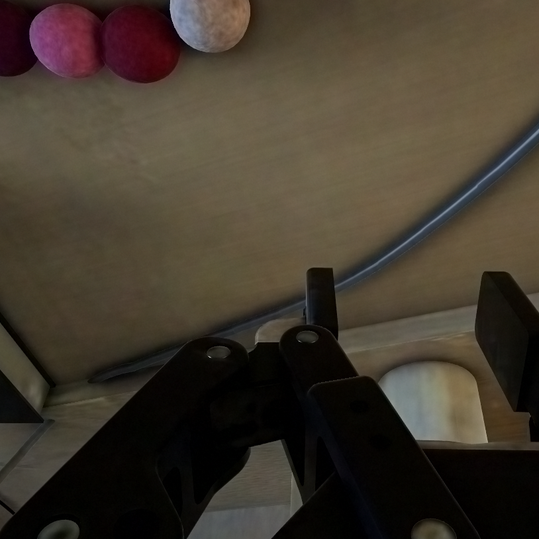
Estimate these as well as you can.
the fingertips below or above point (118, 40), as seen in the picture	below
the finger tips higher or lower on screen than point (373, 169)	lower
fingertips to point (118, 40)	13 cm
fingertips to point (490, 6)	12 cm
